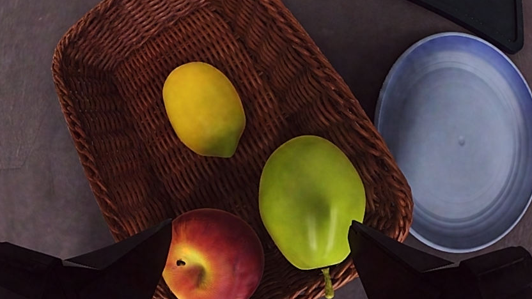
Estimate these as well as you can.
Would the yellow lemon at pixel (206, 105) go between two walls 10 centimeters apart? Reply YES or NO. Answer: YES
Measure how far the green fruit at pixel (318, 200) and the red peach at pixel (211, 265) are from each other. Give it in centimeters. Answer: Roughly 7 centimeters in a straight line.
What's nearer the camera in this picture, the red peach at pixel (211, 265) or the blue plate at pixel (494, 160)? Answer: The red peach is in front.
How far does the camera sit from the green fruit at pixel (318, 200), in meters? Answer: About 0.14 meters.
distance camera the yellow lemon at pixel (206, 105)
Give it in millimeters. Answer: Estimated at 180 millimeters.
